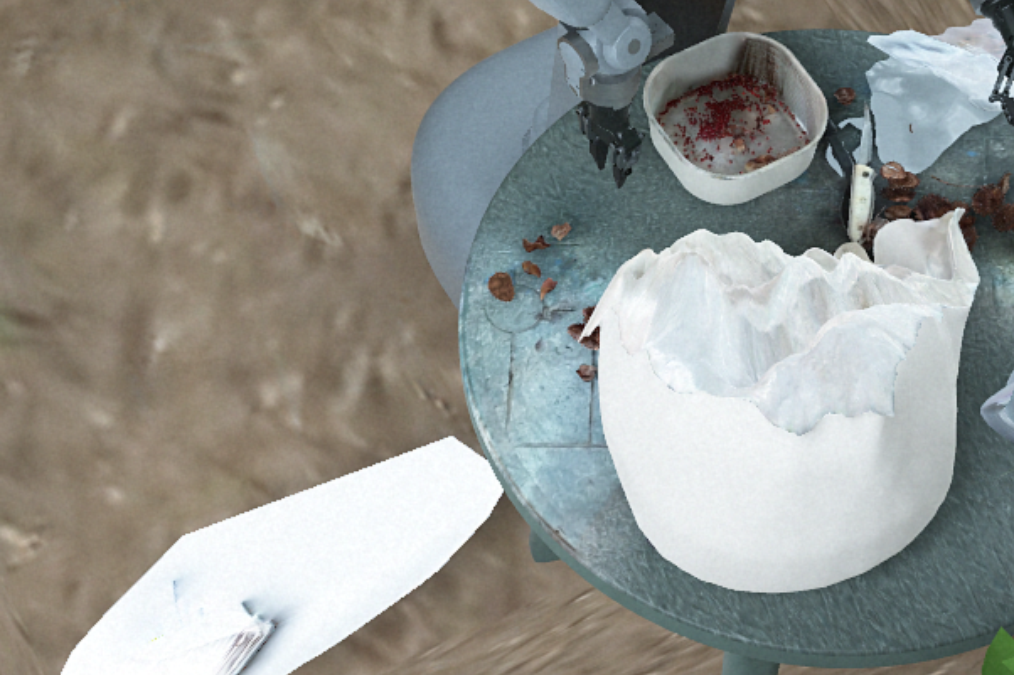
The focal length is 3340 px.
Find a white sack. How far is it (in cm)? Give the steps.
Position in the image: (782, 387)
Edge pixels: (603, 422), (956, 392)
Size in pixels = sqrt((956 - 603)^2 + (422 - 392)^2) = 354 px
True size: about 41.6 cm
Distance from the camera = focal length * true size / size in pixels = 3340 * 41.6 / 354 = 392.5 cm
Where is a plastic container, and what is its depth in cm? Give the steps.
Position in the image: (794, 125)
Edge pixels: (660, 153), (811, 78)
Size in pixels = sqrt((811 - 660)^2 + (153 - 78)^2) = 169 px
True size: about 21.6 cm
Distance from the camera = focal length * true size / size in pixels = 3340 * 21.6 / 169 = 426.9 cm
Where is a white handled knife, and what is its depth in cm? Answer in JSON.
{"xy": [856, 221], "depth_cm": 421.2}
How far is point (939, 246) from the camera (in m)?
4.13
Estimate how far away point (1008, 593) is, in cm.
395.0
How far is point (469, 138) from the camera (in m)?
4.91
